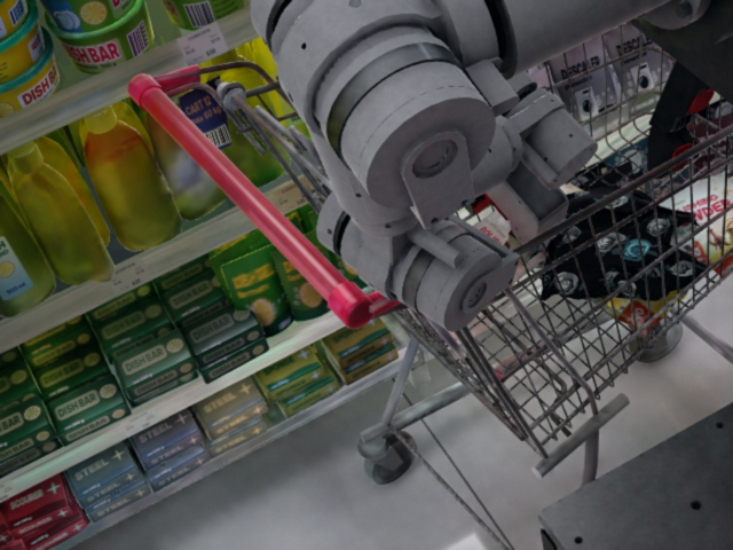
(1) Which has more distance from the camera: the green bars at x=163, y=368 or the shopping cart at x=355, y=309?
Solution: The green bars.
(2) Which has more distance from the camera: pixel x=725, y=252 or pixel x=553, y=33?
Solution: Pixel x=725, y=252.
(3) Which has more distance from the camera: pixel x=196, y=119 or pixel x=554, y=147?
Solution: Pixel x=196, y=119.
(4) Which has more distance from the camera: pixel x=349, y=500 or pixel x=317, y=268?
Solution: Pixel x=349, y=500.
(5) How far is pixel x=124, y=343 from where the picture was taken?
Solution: 6.0 feet.
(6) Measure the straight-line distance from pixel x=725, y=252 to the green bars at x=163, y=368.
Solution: 2.6 feet.
